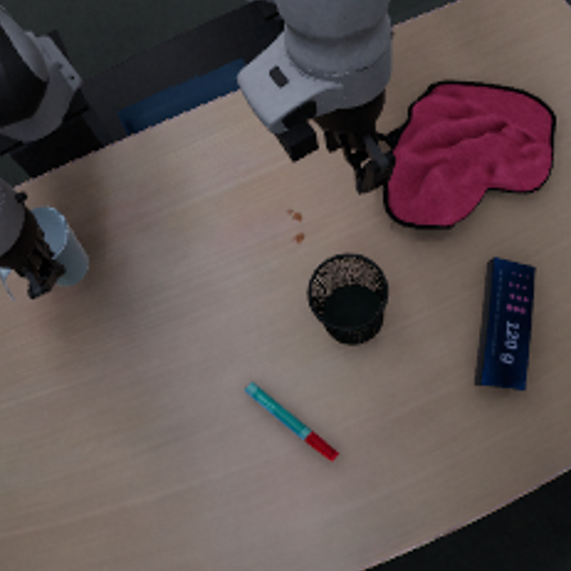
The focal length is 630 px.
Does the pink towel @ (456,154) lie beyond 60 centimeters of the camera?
yes
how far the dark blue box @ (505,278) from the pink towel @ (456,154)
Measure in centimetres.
about 19.2 centimeters
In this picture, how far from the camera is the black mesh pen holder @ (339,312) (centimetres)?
about 81.7 centimeters
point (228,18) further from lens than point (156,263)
yes
